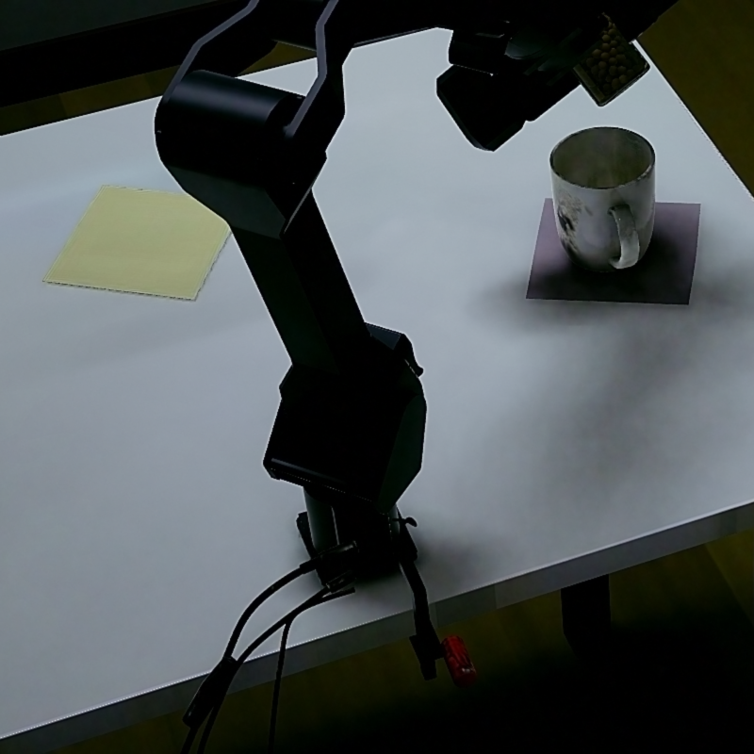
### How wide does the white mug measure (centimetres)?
approximately 7 centimetres

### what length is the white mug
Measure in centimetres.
approximately 11 centimetres

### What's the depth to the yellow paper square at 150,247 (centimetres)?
approximately 174 centimetres

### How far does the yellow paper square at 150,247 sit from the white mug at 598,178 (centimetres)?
approximately 34 centimetres

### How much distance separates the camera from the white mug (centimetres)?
approximately 172 centimetres

